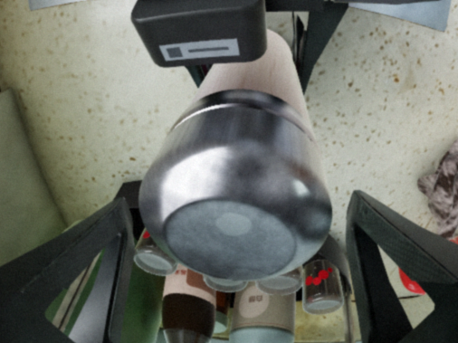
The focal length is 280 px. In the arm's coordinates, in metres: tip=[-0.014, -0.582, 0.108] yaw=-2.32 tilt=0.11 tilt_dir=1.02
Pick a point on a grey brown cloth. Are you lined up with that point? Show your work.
Grey brown cloth: at (457, 198)
Spot straight below the gripper: (253, 73)
Error right in the image: about 0.260 m
Error up in the image: about -0.135 m
Image right, in the arm's axes = (cos(yaw), sin(yaw)) = (cos(-2.32), sin(-2.32)) = (-0.681, -0.732)
Image up, in the arm's axes = (-sin(yaw), cos(yaw)) = (0.732, -0.681)
Move = error right * image right + error up * image up = 0.260 * (-0.681, -0.732) + (-0.135) * (0.732, -0.681) = (-0.276, -0.098) m
New position = tip + move = (-0.014, -0.582) + (-0.276, -0.098) = (-0.290, -0.680) m
Distance to move = sqrt((-0.276)^2 + (-0.098)^2) = 0.293 m
Lined up (within 0.02 m)? 0.293 >= 0.02, so no
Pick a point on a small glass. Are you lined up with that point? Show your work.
Small glass: at (329, 296)
Spot straight below the gripper: (253, 73)
Error right in the image: about 0.103 m
Error up in the image: about -0.256 m
Image right, in the arm's axes = (cos(yaw), sin(yaw)) = (cos(-2.32), sin(-2.32)) = (-0.681, -0.732)
Image up, in the arm's axes = (-sin(yaw), cos(yaw)) = (0.732, -0.681)
Move = error right * image right + error up * image up = 0.103 * (-0.681, -0.732) + (-0.256) * (0.732, -0.681) = (-0.258, 0.099) m
New position = tip + move = (-0.014, -0.582) + (-0.258, 0.099) = (-0.272, -0.483) m
Distance to move = sqrt((-0.258)^2 + 0.099^2) = 0.276 m
Lined up (within 0.02 m)? 0.276 >= 0.02, so no
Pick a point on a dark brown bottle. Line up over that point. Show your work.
Dark brown bottle: at (191, 322)
Spot straight below the gripper: (253, 73)
Error right in the image: about -0.055 m
Error up in the image: about -0.211 m
Image right, in the arm's axes = (cos(yaw), sin(yaw)) = (cos(-2.32), sin(-2.32)) = (-0.681, -0.732)
Image up, in the arm's axes = (-sin(yaw), cos(yaw)) = (0.732, -0.681)
Move = error right * image right + error up * image up = -0.055 * (-0.681, -0.732) + (-0.211) * (0.732, -0.681) = (-0.117, 0.184) m
New position = tip + move = (-0.014, -0.582) + (-0.117, 0.184) = (-0.131, -0.398) m
Distance to move = sqrt((-0.117)^2 + 0.184^2) = 0.218 m
Lined up before the move (within 0.02 m)? 0.218 >= 0.02, so no
